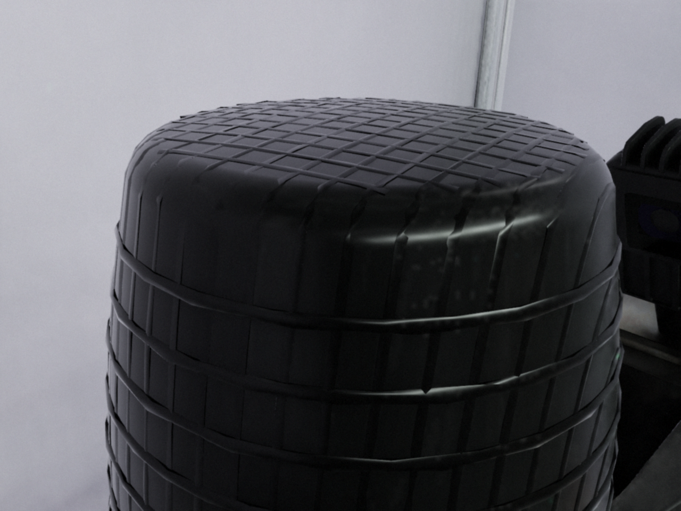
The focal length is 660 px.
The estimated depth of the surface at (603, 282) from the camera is 43 mm.
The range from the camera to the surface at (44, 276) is 375 mm.
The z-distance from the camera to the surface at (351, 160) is 41 mm.
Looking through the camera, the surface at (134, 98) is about 380 mm away.
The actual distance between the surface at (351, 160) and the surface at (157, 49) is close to 374 mm.
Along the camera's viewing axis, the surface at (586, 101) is 590 mm out.
